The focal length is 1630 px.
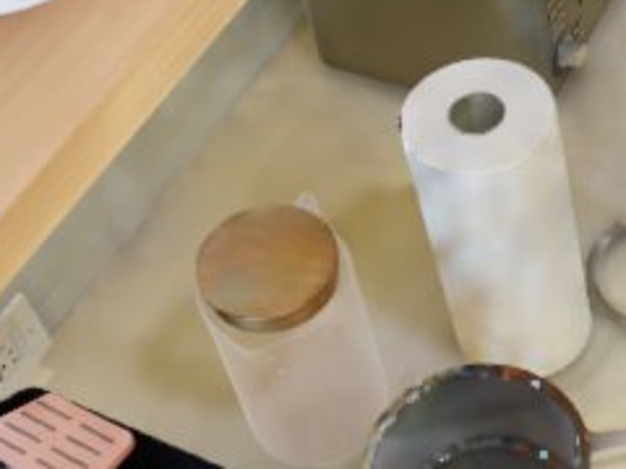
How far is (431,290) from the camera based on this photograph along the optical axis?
1449mm

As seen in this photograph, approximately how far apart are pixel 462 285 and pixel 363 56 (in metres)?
0.387

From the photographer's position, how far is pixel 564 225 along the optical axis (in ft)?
4.112

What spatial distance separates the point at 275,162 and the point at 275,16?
0.166 meters

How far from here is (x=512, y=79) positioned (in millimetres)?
1212

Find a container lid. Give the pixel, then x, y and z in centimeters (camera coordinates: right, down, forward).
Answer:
(249, 282), at (-4.7, 3.6, 123.4)

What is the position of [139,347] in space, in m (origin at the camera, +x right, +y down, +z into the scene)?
(-0.151, 0.099, 1.476)

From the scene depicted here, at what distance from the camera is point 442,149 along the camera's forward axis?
1182mm

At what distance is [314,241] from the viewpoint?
1247 mm

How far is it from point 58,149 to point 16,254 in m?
0.059

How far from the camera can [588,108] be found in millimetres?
1548

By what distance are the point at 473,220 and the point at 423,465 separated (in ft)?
0.764

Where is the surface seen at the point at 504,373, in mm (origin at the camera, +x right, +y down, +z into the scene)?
(147, 107, 1255)

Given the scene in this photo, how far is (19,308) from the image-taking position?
4.702 feet

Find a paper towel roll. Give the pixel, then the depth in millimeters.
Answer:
(489,131), 1184 millimeters

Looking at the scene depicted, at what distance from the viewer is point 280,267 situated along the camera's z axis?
1.238m
